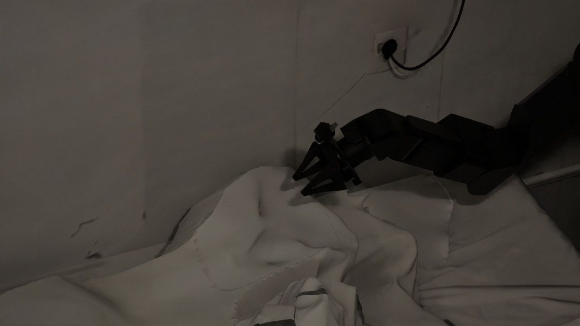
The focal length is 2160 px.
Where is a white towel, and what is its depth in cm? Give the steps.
Location: (286, 239)
Opposite edges: (200, 257), (323, 210)
Size in the image = √((323 − 200)² + (257 − 210)²) = 132 px
True size ≈ 25.3 cm
Distance = focal length × true size ÷ size in the image = 2160 × 25.3 ÷ 132 = 414.0 cm
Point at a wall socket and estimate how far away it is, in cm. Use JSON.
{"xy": [385, 35], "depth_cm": 406.4}
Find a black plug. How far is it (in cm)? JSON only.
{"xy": [390, 50], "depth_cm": 406.3}
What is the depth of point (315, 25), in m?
3.982
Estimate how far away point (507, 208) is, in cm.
426.9
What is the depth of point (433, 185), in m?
4.315
